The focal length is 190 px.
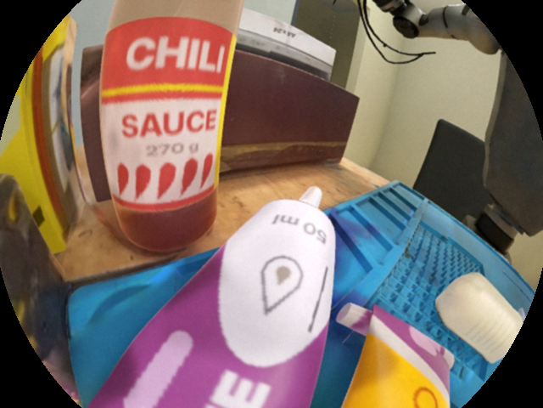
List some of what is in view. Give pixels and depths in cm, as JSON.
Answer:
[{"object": "chili sauce bottle", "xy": [168, 61], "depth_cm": 3.5}, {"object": "white case shell", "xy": [455, 307], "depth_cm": 4.5}, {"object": "glue tube", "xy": [397, 356], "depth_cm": 2.8}]

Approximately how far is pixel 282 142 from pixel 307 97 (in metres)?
0.045

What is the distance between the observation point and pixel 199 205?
0.069 metres

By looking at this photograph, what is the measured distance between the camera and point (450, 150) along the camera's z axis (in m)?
0.545

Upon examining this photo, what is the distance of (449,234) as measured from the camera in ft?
0.390

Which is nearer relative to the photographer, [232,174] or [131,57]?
[131,57]

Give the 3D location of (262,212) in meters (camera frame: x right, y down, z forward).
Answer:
(-0.003, 0.002, 0.059)

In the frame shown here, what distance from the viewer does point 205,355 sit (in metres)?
0.027

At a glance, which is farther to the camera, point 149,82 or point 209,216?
point 209,216

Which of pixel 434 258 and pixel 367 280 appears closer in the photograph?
pixel 367 280

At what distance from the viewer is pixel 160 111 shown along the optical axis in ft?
0.138

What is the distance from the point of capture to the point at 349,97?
17.5cm

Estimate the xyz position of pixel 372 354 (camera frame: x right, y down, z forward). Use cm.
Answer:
(2.3, 3.4, 3.0)

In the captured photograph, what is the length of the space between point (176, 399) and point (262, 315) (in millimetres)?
26

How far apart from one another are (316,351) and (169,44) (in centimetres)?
8.2

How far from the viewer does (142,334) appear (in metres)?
0.029

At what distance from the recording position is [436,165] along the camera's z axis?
0.616 metres

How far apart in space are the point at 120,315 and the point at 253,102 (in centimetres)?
13.1
